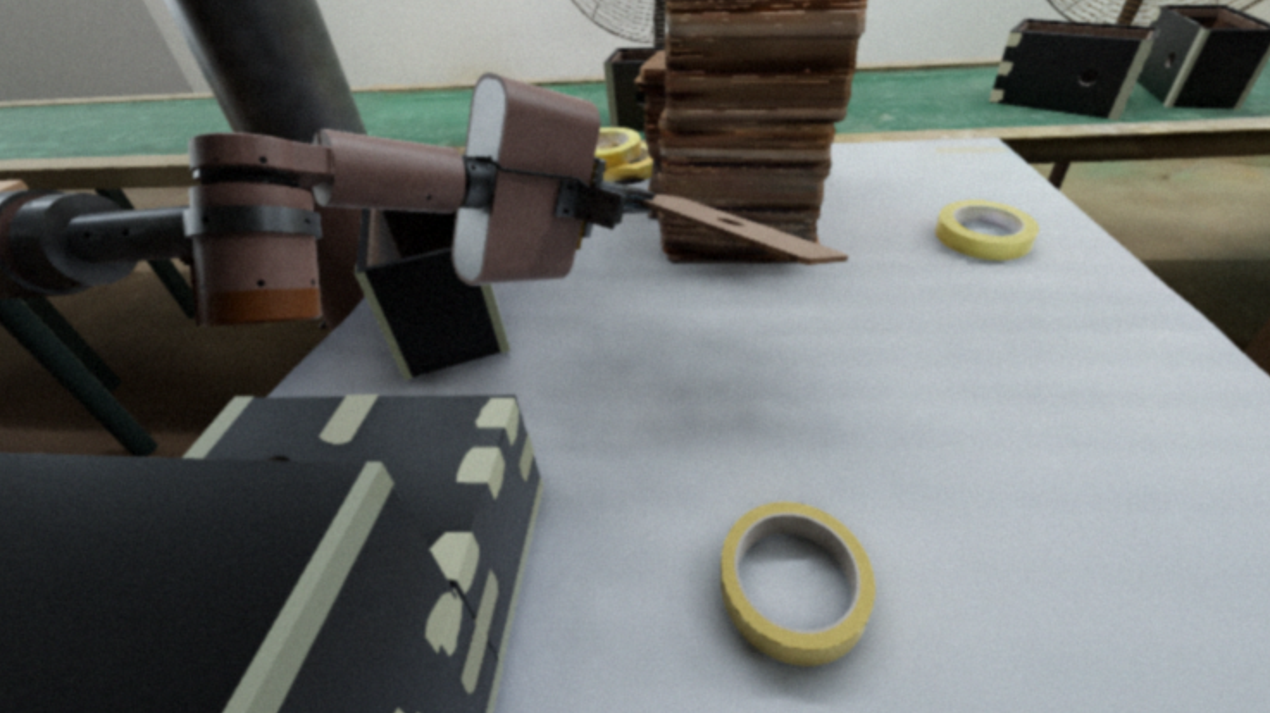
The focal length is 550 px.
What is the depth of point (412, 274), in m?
0.51
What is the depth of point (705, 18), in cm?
55.1
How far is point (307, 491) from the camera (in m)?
0.21
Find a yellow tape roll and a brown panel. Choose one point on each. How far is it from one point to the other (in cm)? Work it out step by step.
Yellow tape roll: pixel (760, 631), depth ~ 33.6 cm
Brown panel: pixel (760, 233), depth ~ 47.0 cm
Difference in the image plane ~ 25.9 cm
Depth difference = 47.0 - 33.6 = 13.4 cm
Distance = sqrt(difference in the image plane**2 + depth difference**2) = sqrt(25.9**2 + 13.4**2) = 29.2 cm
